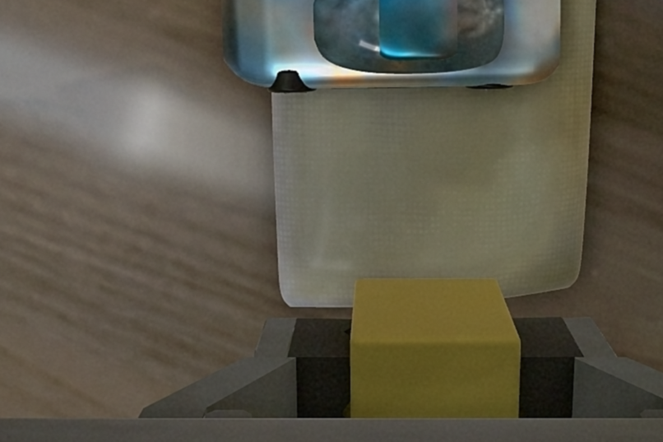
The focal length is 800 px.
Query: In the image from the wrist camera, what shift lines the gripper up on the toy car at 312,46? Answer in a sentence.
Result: It needs 0.9 in to the left and 1.9 in up.
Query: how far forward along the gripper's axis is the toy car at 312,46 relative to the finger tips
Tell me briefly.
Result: Something like 2.0 in.
